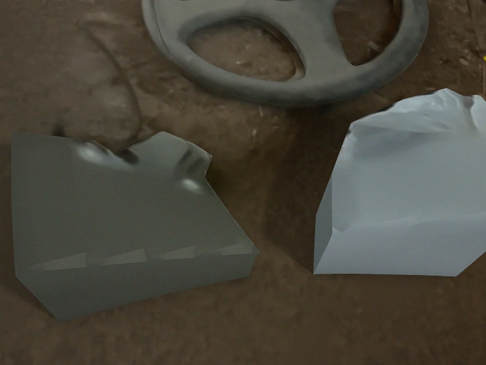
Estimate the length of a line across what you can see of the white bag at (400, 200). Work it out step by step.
Actual size ≈ 20.0 cm
Endpoints: (399, 274), (402, 99)
Size in the image = √((402 - 399)² + (274 - 99)²) = 175 px
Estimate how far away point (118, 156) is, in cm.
55.3
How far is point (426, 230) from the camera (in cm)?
47.0
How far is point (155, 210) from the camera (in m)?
0.484
